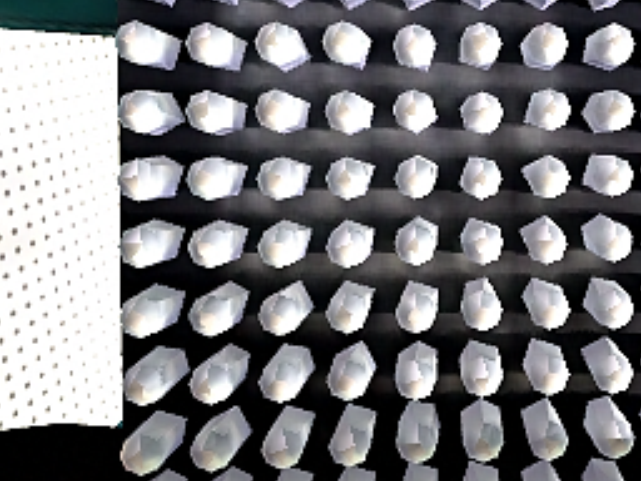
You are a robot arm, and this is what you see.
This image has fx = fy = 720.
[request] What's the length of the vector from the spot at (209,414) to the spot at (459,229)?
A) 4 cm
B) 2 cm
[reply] A
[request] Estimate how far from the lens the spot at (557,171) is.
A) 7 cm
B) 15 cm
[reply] A
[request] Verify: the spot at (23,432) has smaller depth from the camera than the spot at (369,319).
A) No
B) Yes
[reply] B
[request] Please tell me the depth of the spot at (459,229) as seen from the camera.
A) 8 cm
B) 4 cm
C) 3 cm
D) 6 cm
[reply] A
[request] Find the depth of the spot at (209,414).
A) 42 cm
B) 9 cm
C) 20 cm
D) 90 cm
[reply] B
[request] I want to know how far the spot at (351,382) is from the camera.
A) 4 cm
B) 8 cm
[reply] B
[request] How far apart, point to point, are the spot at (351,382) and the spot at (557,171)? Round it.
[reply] 3 cm
